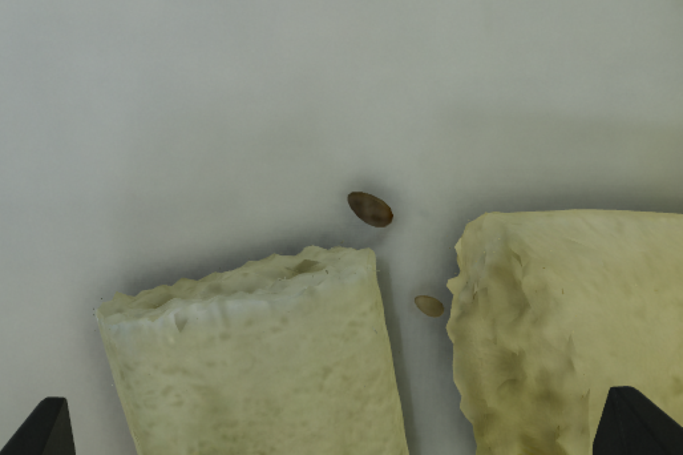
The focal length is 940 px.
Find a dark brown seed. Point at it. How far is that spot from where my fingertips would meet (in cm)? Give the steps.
Where the fingertips would meet: at (333, 423), depth ≈ 13.2 cm
Dark brown seed: at (375, 213), depth ≈ 23.3 cm
Forward = object depth − fingertip depth = 23.3 − 13.2 = 10.1 cm
Right of the fingertips ≈ 1.8 cm
Down from the fingertips ≈ -2.3 cm
Straight-line distance = √(forward² + right² + down²) = √(10.1² + 1.8² + (-2.3)²) = 10.5 cm
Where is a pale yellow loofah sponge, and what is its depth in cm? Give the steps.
Location: (233, 401)
Edges: (136, 449), (401, 406)
Size in the image = √((401 − 136)² + (449 − 406)²) = 268 px
Actual size ≈ 6.0 cm
Depth = focal length × actual size ÷ size in the image = 940 × 6.0 ÷ 268 = 21.0 cm
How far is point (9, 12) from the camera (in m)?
0.232
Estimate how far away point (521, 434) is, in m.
0.218
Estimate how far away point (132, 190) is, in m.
0.237
